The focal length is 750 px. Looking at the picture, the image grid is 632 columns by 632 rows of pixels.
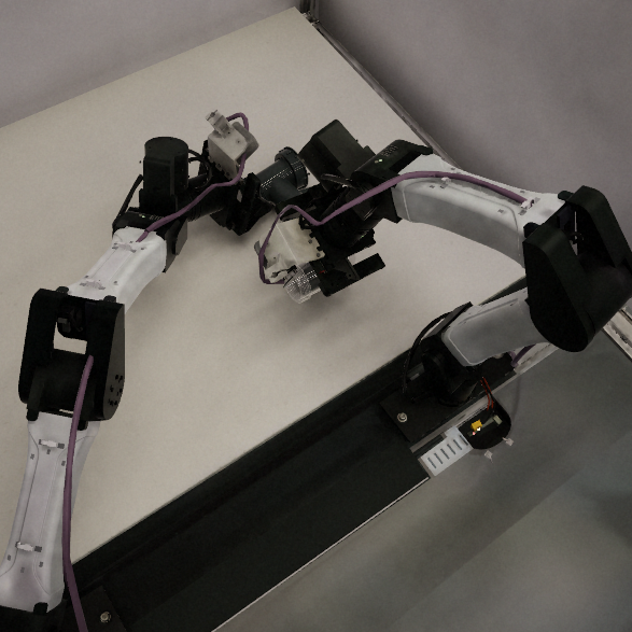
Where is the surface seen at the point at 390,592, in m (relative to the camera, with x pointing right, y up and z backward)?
(0.092, -0.341, -0.924)

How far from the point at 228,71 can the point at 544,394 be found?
77.8 cm

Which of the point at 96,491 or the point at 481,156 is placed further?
the point at 481,156

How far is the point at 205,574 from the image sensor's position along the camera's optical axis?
0.92 meters

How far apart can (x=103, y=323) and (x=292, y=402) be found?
1.147 feet

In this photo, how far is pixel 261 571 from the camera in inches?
36.45

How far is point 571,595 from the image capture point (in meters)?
0.93

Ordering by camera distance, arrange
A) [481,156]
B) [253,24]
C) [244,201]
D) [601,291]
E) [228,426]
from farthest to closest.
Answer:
[253,24] → [481,156] → [244,201] → [228,426] → [601,291]

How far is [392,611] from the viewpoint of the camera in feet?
3.00

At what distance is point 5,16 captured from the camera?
110.8 centimetres

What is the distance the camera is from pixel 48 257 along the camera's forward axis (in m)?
1.14

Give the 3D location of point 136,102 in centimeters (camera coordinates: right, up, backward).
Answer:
(-30.8, 36.6, -129.1)

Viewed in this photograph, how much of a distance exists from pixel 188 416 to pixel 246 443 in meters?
0.09

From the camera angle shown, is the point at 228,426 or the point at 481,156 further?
the point at 481,156

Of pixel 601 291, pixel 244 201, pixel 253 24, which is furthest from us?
pixel 253 24

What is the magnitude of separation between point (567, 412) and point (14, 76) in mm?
986

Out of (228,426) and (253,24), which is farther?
(253,24)

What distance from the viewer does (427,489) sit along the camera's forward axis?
98.7 centimetres

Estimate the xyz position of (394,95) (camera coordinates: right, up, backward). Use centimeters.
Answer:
(14.6, 41.0, -139.0)

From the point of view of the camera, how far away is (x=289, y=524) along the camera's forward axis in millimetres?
954

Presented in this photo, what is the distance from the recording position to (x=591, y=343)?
1098 millimetres

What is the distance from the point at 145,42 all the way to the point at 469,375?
0.80m

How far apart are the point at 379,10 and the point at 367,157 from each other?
21.83 inches
